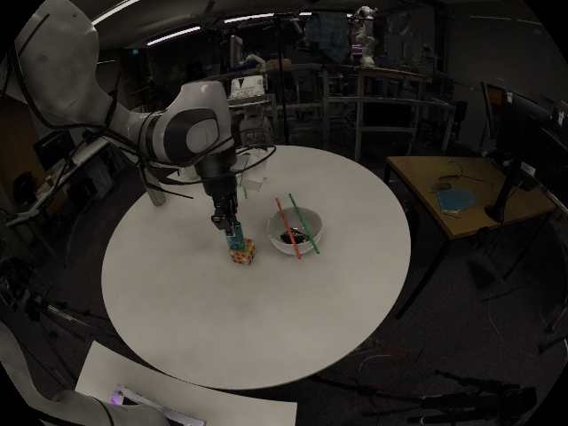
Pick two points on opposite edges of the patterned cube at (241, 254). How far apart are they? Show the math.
Actual size ~ 7.7 cm
Edge pixels: (232, 261), (254, 246)
Size in pixels = sqrt((254 - 232)**2 + (261 - 246)**2) = 27 px
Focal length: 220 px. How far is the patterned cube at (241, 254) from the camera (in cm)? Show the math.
Depth = focal length * actual size / size in pixels = 220 * 7.7 / 27 = 62.7 cm
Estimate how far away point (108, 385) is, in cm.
30.4
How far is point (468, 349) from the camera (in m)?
0.803
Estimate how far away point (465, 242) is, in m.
1.419
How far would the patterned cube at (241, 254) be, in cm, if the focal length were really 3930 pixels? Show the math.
Depth = focal length * actual size / size in pixels = 3930 * 7.7 / 27 = 1120.8 cm
